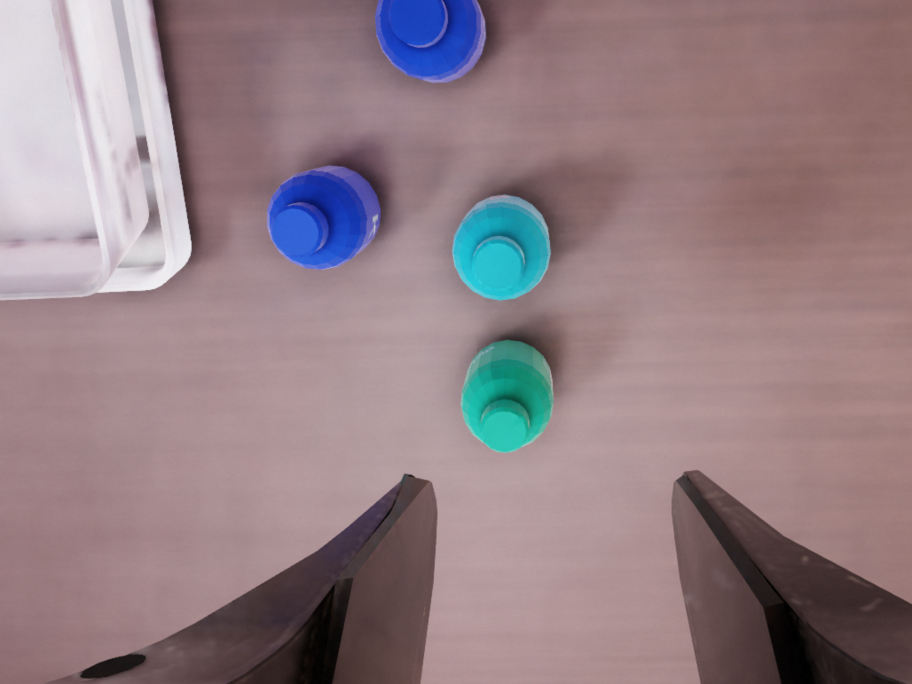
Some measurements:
TCP lateral offset to the point at (x=87, y=120) ... Left by 11cm
camera range to the point at (x=87, y=120) ... 18cm
left or right from the gripper to the point at (x=66, y=279) ... Left
end effector to the green container @ (x=513, y=362) axial ... 6cm
the point at (x=66, y=279) ahead of fingertips along the gripper's axis ... 7cm
